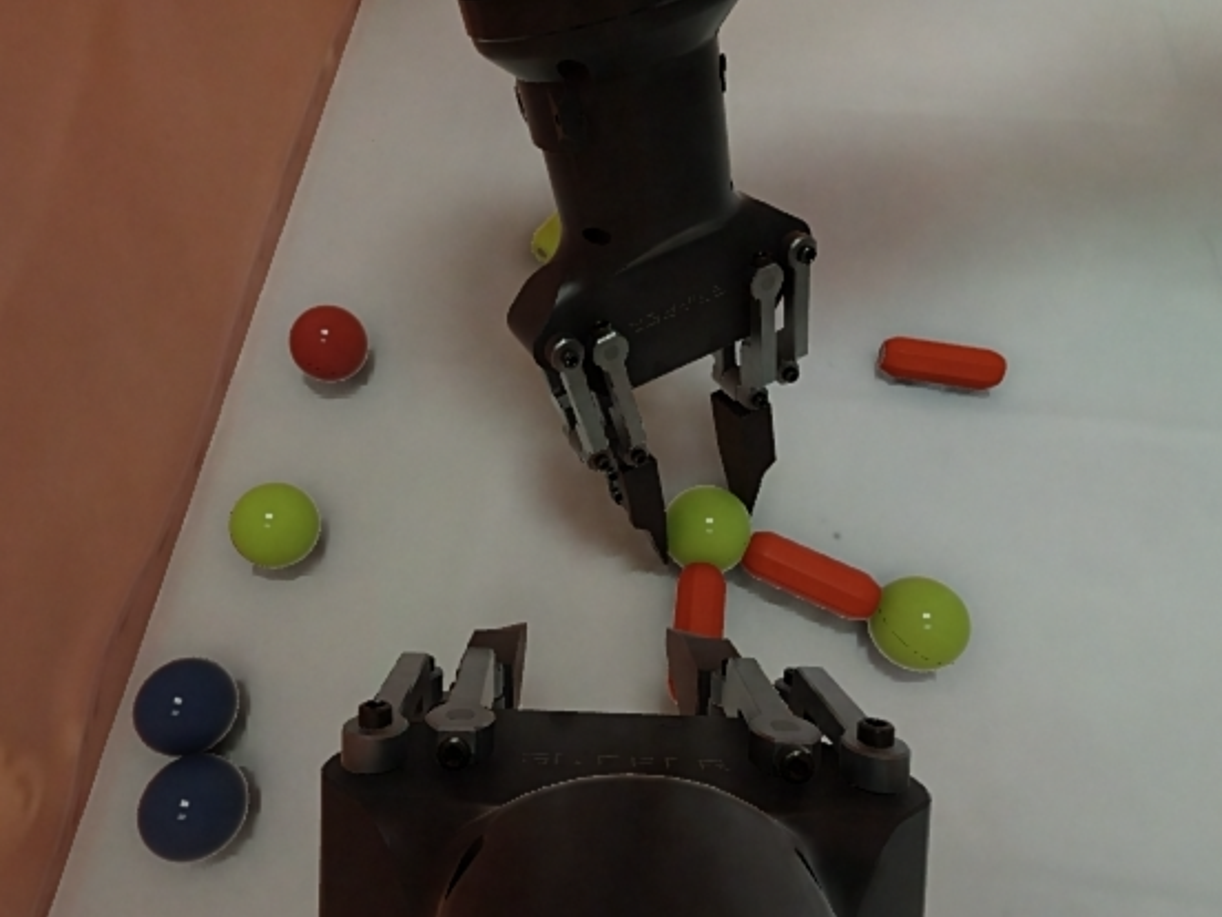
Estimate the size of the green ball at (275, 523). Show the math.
Physical span: about 3.3 cm
Edges: (243, 556), (306, 494)
Span in pixels = sqrt((306 - 243)^2 + (556 - 494)^2) = 88 px
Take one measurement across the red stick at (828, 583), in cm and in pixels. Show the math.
Physical span: about 5.1 cm
Edges: (746, 547), (878, 605)
Span in pixels = sqrt((878 - 746)^2 + (605 - 547)^2) = 144 px
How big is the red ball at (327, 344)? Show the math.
Physical span: about 3.4 cm
Edges: (288, 344), (369, 344)
Span in pixels = 369 - 288 = 81 px
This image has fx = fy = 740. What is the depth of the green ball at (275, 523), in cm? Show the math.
Depth = focal length * physical span / span in pixels = 740 * 3.3 / 88 = 27.8 cm
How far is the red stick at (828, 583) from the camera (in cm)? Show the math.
Depth = focal length * physical span / span in pixels = 740 * 5.1 / 144 = 26.2 cm
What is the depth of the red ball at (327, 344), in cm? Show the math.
Depth = focal length * physical span / span in pixels = 740 * 3.4 / 81 = 31.1 cm
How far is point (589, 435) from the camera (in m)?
0.224
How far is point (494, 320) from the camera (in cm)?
35.9
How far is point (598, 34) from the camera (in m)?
0.154
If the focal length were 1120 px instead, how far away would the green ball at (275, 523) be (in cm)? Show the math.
Depth = focal length * physical span / span in pixels = 1120 * 3.3 / 88 = 42.0 cm
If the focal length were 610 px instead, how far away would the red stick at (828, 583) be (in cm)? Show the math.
Depth = focal length * physical span / span in pixels = 610 * 5.1 / 144 = 21.6 cm
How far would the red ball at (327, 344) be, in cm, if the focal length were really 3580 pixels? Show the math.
Depth = focal length * physical span / span in pixels = 3580 * 3.4 / 81 = 150.3 cm
